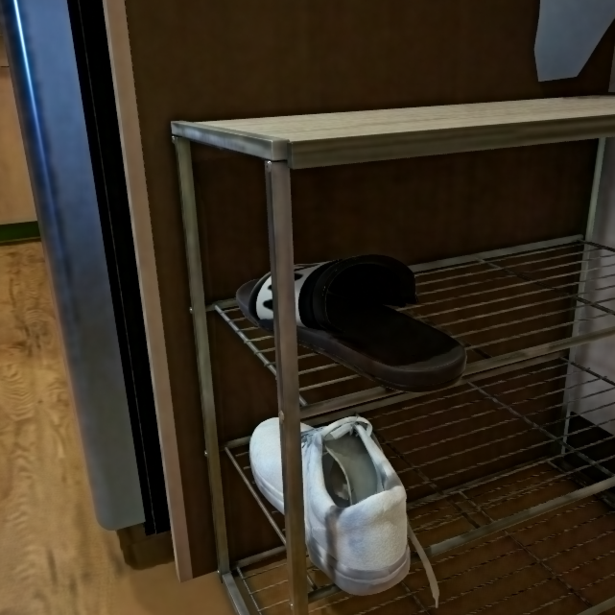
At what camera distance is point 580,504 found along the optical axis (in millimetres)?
1047

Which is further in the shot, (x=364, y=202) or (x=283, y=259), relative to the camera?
(x=364, y=202)

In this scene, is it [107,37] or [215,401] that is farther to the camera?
[215,401]

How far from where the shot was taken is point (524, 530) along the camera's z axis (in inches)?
39.08

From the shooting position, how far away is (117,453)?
2.768ft

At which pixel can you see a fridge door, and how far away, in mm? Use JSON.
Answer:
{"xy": [58, 153], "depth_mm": 709}

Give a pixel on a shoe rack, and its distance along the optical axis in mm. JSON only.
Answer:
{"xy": [351, 136], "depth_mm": 457}

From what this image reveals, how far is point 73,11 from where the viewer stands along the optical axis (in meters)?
0.680

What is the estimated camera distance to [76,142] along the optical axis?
713 mm

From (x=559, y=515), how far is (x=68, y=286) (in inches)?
30.91

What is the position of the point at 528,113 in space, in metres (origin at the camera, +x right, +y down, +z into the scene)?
(0.211, -0.185, 0.620)

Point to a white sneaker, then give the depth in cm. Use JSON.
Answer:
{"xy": [351, 484], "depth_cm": 65.9}

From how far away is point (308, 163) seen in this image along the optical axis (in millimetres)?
444

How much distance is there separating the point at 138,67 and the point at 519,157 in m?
0.541

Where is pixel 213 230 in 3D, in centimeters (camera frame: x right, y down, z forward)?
(-11.2, -9.1, 77.0)

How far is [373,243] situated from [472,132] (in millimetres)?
381

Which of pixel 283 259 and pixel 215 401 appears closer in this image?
pixel 283 259

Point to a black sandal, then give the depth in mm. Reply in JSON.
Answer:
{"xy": [344, 321], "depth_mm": 651}

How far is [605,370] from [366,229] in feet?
1.620

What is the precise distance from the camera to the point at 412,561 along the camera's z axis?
0.634m

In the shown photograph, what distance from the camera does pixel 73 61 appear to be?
689mm
